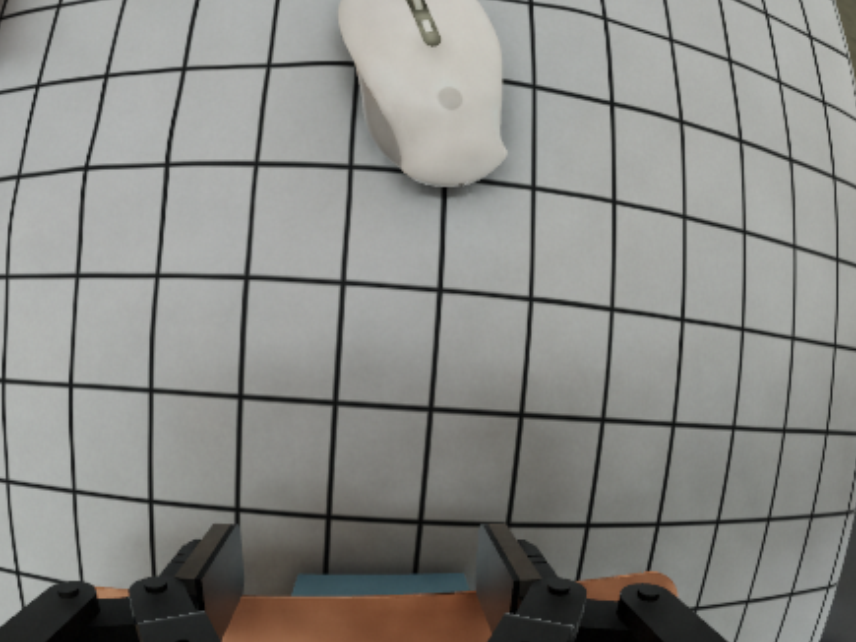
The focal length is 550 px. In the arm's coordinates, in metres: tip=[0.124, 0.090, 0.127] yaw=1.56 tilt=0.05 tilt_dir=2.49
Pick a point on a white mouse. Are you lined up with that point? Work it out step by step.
White mouse: pixel (388, 30)
Where the gripper would land: (356, 487)
Gap right in the picture ≈ 0.013 m
Gap up in the picture ≈ 0.176 m
Picture right, in the arm's axes = (cos(yaw), sin(yaw)) = (cos(1.56), sin(1.56)) = (0.011, 1.000)
Picture up, in the arm's axes = (-sin(yaw), cos(yaw)) = (-1.000, 0.011)
Move = gap right × picture right + gap up × picture up = 0.013 × (0.011, 1.000) + 0.176 × (-1.000, 0.011) = (-0.176, 0.015) m
Target = tip + move = (0.124, 0.090) + (-0.176, 0.015) = (-0.052, 0.105) m
Length of the move = √((-0.176)² + 0.015²) = 0.177 m
Lined up (within 0.02 m)? 0.177 ≥ 0.02, so no
